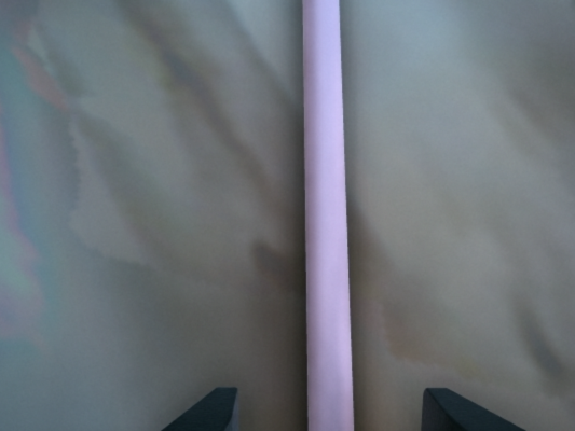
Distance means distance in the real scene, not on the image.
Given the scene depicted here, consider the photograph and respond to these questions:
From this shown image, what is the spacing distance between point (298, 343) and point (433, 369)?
0.087ft

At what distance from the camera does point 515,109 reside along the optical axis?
0.145 m

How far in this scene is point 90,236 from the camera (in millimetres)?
131

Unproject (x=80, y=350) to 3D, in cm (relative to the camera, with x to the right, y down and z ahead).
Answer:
(-4.0, 2.6, 12.1)

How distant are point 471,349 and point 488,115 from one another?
0.179ft

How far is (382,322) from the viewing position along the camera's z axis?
0.125 metres

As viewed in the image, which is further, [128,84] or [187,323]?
[128,84]

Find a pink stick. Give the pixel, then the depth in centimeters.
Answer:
(322,247), 12.2 centimeters

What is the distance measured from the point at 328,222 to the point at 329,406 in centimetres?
3.5

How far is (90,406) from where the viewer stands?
0.117 metres

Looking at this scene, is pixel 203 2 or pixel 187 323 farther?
pixel 203 2

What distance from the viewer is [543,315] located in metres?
0.126

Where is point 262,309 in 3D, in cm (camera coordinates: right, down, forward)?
(-0.5, 1.9, 12.5)

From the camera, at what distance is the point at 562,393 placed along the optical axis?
12.0 cm

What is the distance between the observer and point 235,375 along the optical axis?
0.120 m

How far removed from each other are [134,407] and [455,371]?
62 millimetres

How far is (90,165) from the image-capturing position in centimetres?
13.7
